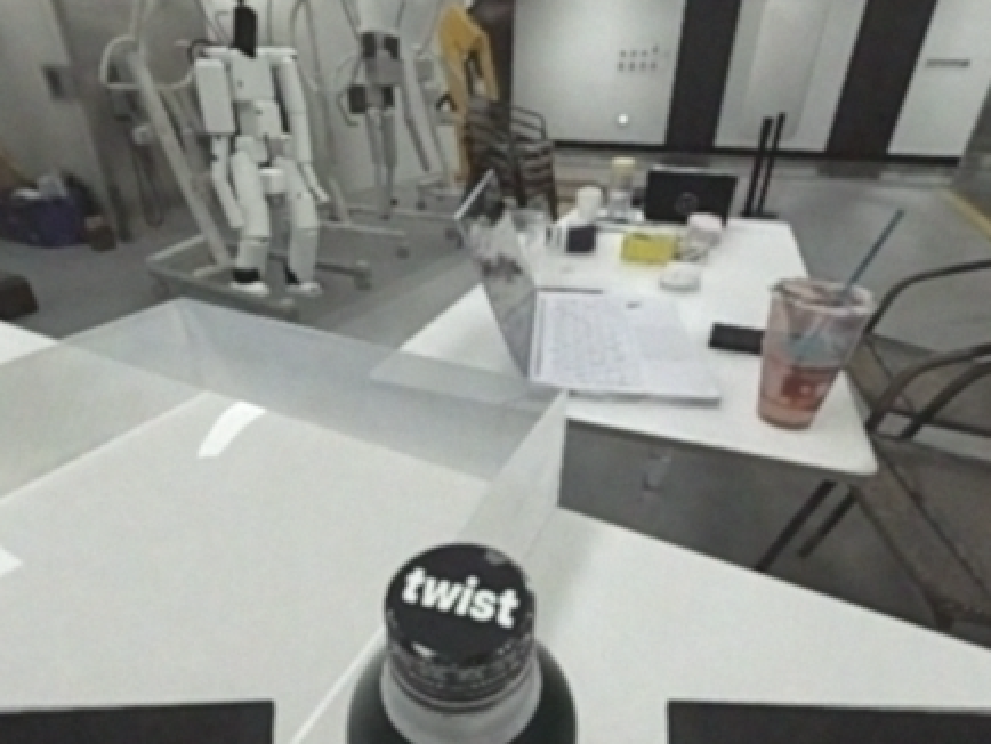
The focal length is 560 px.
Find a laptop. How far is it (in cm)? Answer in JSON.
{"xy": [615, 354], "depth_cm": 77.5}
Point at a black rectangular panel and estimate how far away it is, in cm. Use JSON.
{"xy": [667, 190], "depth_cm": 150.2}
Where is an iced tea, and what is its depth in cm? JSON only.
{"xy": [820, 350], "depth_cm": 56.8}
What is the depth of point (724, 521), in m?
1.482
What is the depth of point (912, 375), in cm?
103.2
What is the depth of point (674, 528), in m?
1.461
